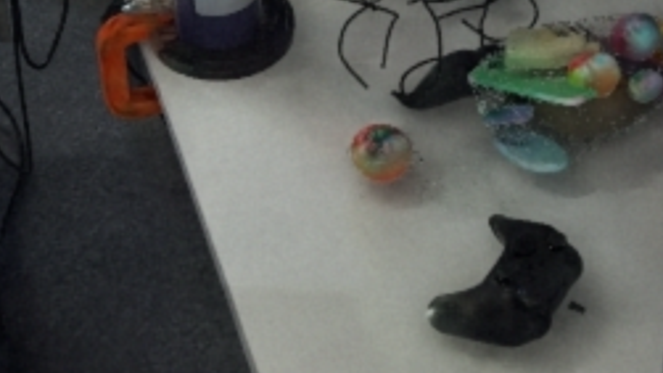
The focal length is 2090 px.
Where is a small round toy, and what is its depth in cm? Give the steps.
Location: (389, 170)
Endpoints: (351, 153), (409, 153)
Size in the image = 409 - 351 = 58 px
Physical size ≈ 5.6 cm
Depth = focal length * physical size / size in the image = 2090 * 5.6 / 58 = 201.8 cm
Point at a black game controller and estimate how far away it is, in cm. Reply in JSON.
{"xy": [534, 252], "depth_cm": 193.8}
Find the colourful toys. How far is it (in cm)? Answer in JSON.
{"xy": [632, 83], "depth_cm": 205.9}
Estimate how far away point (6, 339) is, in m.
2.848
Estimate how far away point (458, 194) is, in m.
2.068
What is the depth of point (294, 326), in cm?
197.2
